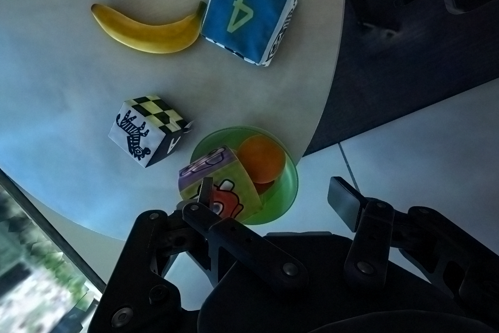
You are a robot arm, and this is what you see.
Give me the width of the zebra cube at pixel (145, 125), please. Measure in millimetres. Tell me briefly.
Around 109 mm, I'd say.
